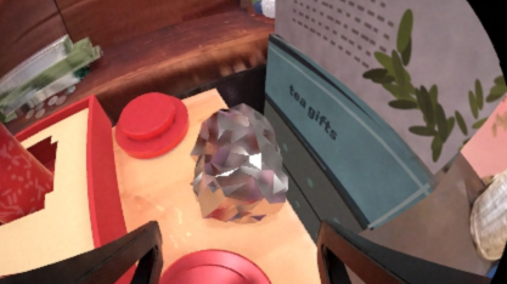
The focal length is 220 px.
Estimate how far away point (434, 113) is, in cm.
13.7
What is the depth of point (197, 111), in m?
0.278
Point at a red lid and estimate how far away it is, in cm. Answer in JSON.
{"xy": [137, 126], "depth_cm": 22.0}
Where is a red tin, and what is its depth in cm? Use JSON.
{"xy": [21, 187], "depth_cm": 14.0}
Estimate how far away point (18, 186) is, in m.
0.137
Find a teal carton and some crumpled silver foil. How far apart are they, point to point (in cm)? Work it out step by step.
Teal carton: pixel (347, 141), depth ~ 25.3 cm
Crumpled silver foil: pixel (223, 162), depth ~ 15.6 cm
Offset in the image plane ~ 15.4 cm
Depth offset = 25.3 - 15.6 = 9.7 cm
Straight-line distance = sqrt(offset in the image plane**2 + depth offset**2) = sqrt(15.4**2 + 9.7**2) = 18.2 cm
